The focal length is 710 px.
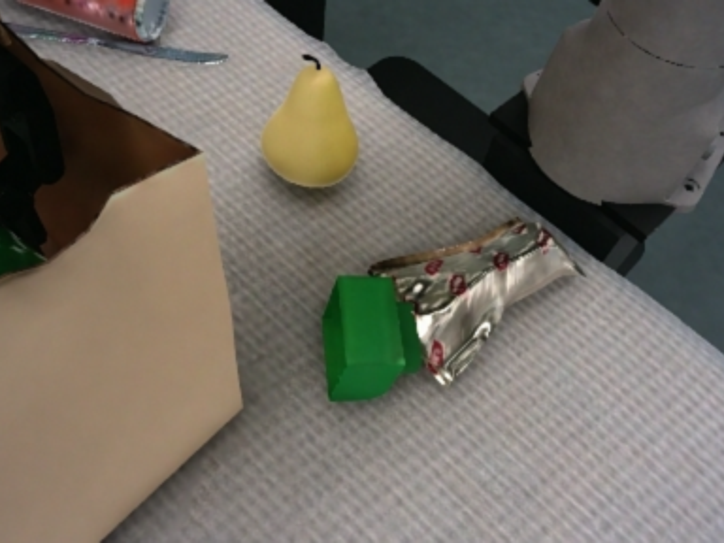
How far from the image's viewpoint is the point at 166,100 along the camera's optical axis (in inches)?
23.76

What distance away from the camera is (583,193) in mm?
584

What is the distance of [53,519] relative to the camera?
13.47 inches

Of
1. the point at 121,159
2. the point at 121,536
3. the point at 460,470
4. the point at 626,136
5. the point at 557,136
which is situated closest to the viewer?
the point at 121,159

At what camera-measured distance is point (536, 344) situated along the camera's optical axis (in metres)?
0.518

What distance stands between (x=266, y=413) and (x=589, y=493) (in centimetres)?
22.0

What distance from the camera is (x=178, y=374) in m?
0.345

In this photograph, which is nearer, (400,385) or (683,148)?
(400,385)

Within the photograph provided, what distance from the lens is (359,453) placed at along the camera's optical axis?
46.4cm

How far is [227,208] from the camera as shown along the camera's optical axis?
0.553 metres

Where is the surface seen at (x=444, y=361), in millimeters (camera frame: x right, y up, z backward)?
(56, -61, -480)

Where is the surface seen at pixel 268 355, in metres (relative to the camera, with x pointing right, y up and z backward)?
(-0.065, -0.058, -0.493)

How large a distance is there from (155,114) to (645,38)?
15.12 inches

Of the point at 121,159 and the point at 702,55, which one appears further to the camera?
the point at 702,55

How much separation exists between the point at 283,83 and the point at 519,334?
30.1cm

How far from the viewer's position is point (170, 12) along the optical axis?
659 millimetres

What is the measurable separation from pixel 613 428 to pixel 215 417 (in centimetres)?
27.1
